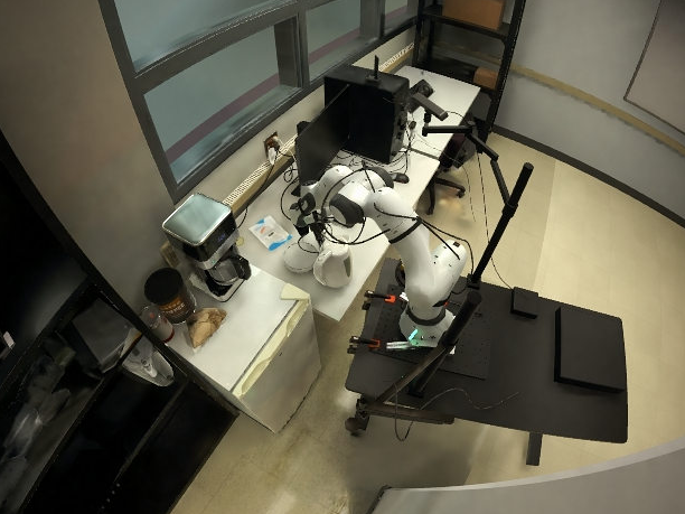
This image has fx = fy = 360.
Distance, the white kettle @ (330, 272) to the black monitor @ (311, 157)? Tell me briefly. About 53 cm apart.
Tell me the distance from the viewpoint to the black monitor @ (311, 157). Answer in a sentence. It's about 159 cm away.
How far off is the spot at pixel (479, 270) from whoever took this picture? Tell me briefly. 138 cm or so.
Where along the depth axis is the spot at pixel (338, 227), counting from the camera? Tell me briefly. Estimated at 179 cm.
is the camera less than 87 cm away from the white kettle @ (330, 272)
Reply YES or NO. NO
